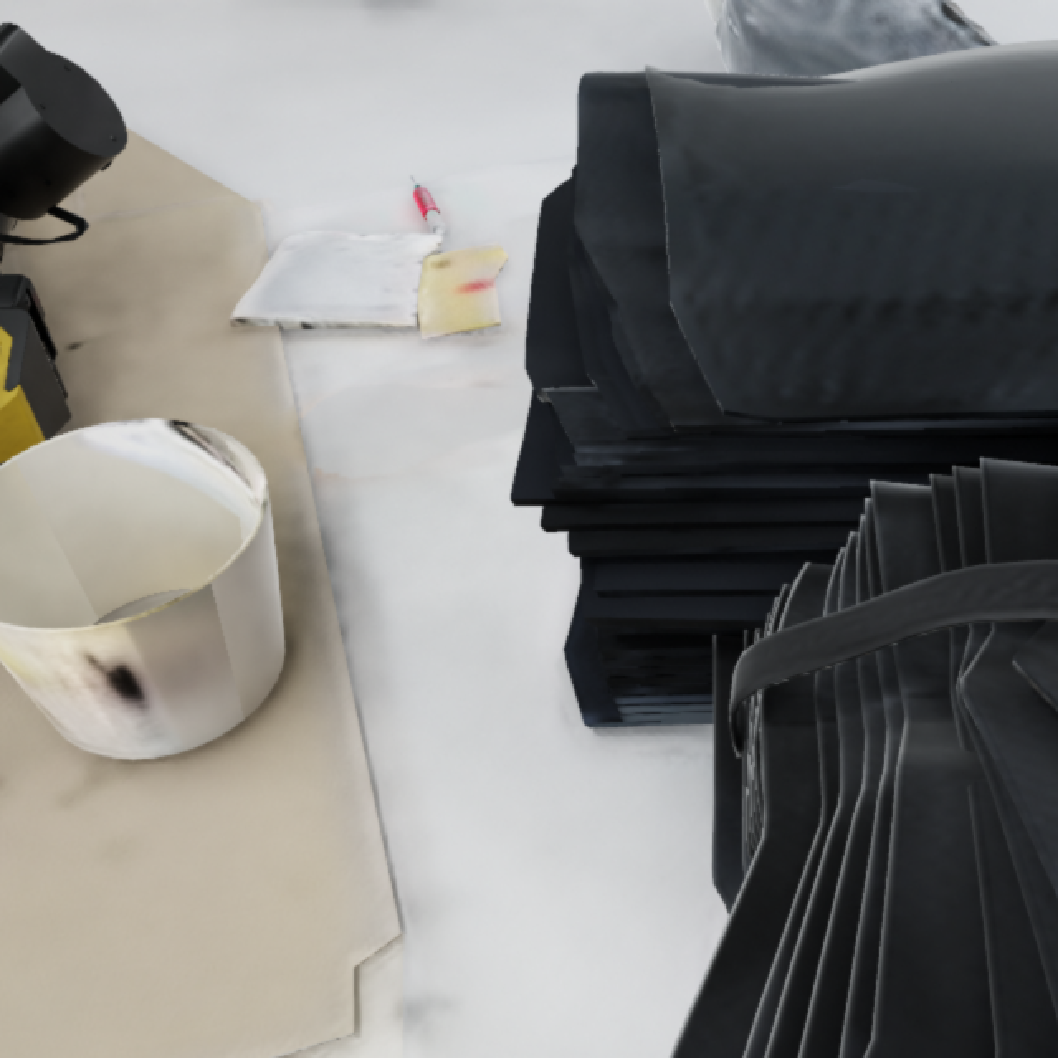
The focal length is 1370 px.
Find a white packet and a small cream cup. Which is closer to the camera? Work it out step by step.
White packet: pixel (384, 265), depth ≈ 76.9 cm
Small cream cup: pixel (88, 614), depth ≈ 56.2 cm
Compare the depths: 56.2 < 76.9
Answer: small cream cup
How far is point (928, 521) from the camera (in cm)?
41.8
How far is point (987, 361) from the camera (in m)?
0.444
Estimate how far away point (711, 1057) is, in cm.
27.5
